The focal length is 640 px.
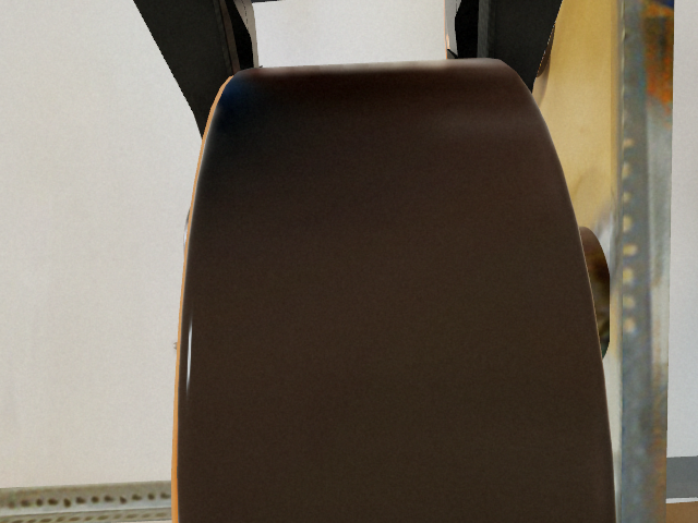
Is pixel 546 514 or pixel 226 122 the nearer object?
pixel 546 514

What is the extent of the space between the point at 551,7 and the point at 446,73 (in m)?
0.034

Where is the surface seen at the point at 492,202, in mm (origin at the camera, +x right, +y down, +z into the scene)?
(16, -7, 73)

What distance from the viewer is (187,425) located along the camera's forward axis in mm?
64

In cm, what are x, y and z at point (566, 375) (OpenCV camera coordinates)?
(2.2, 1.2, 6.5)

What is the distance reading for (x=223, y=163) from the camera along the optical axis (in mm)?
77

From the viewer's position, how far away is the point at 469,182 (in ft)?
0.244

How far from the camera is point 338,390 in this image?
0.065 meters

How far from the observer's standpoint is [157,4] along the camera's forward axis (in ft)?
0.367

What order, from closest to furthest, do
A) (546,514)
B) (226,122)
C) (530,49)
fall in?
(546,514)
(226,122)
(530,49)

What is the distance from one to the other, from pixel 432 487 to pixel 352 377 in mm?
13

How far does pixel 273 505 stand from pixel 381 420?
0.045 feet

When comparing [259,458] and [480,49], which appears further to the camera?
[480,49]

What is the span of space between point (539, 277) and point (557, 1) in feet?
0.222

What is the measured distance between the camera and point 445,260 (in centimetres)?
6.9

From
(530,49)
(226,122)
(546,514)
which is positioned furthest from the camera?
(530,49)

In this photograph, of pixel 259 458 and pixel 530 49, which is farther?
pixel 530 49

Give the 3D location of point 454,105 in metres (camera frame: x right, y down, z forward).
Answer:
(0.014, -0.021, 0.084)

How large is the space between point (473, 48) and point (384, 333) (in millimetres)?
108

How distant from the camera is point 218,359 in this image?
2.59 inches

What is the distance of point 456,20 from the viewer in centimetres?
15.5

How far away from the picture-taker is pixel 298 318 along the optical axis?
0.220ft
